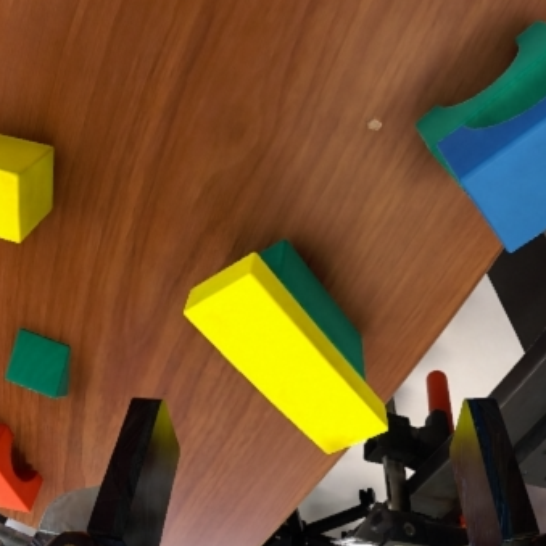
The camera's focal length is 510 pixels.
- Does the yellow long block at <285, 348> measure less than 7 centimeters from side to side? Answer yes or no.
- Yes
